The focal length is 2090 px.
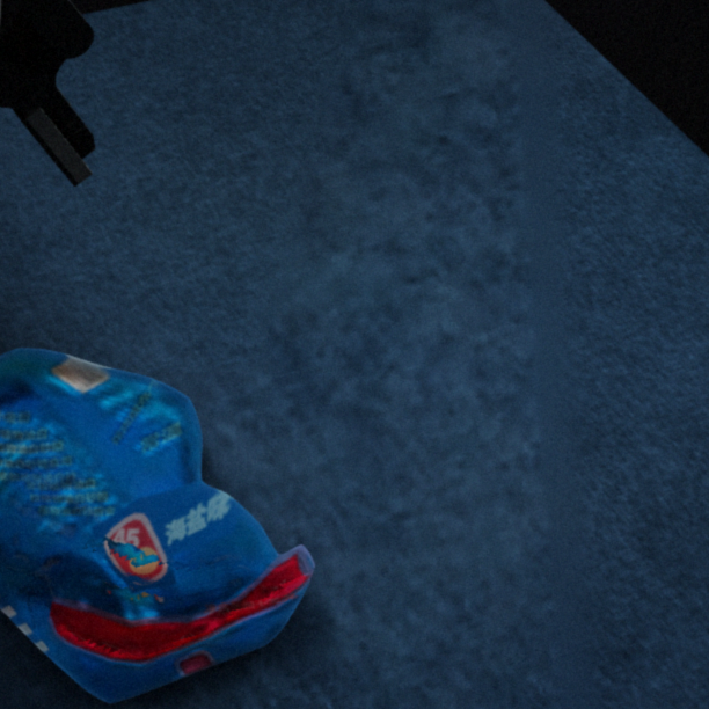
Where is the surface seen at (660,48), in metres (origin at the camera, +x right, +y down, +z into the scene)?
(0.193, -0.193, 1.322)

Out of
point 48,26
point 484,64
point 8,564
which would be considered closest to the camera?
point 48,26

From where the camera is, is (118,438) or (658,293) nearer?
(118,438)

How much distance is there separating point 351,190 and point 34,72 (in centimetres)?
38.0

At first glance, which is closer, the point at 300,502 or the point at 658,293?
the point at 300,502

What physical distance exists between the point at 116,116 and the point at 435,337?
200 millimetres

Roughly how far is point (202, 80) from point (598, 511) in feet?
1.039

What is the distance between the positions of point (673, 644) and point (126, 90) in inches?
15.37

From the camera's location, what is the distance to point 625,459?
83.7 centimetres

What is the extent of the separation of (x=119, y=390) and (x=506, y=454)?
0.161 m

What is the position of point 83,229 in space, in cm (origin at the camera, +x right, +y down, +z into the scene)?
(-11.7, -5.4, 90.4)

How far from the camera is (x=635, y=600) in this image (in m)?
0.779

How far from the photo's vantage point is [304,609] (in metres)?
0.755

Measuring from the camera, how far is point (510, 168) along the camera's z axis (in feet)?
3.205

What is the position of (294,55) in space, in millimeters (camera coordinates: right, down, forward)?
(-29, -147, 1027)

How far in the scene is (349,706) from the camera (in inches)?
28.53

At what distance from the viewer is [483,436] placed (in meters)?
0.837

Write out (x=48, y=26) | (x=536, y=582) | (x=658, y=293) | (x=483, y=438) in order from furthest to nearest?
(x=658, y=293), (x=483, y=438), (x=536, y=582), (x=48, y=26)

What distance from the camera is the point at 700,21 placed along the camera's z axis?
1.305m

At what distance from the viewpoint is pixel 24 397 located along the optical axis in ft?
2.380

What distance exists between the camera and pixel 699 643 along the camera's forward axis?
767 millimetres

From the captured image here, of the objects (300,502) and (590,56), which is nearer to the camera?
(300,502)

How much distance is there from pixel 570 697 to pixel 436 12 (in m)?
0.447
